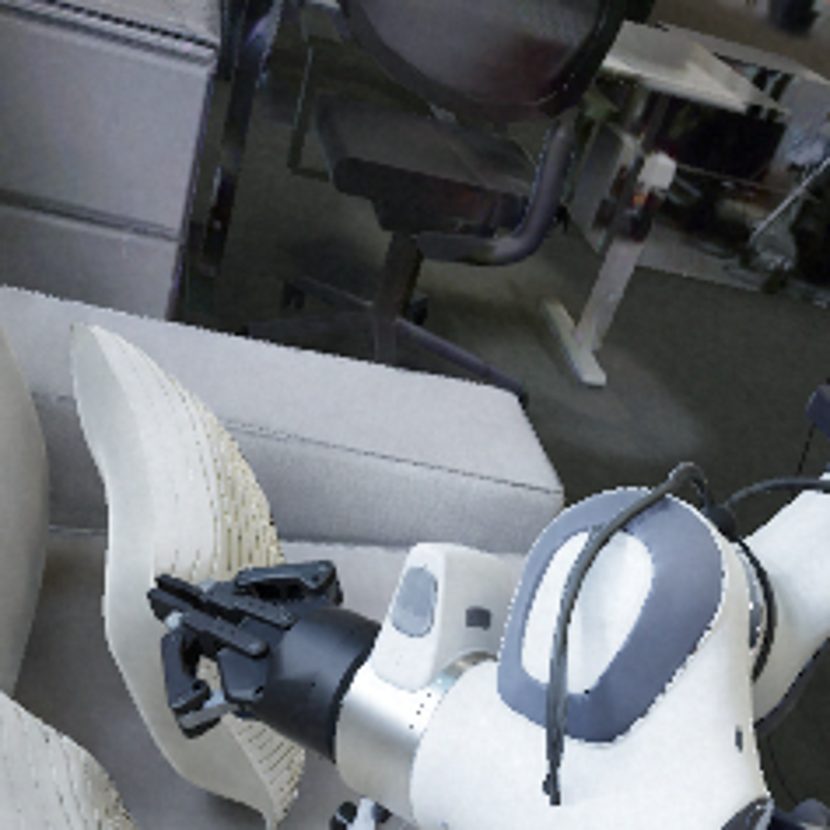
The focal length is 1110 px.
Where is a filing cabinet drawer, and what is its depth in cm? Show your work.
Position in the image: (110, 127)
Edge pixels: (60, 209), (98, 25)
Span in pixels = √((98 - 60)² + (209 - 25)²) = 188 px
Real span ≈ 30.2 cm
Distance = focal length · real span / span in pixels = 1110 · 30.2 / 188 = 178.3 cm
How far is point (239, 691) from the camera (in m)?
0.569
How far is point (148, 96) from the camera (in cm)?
183.0
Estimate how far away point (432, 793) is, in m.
0.488
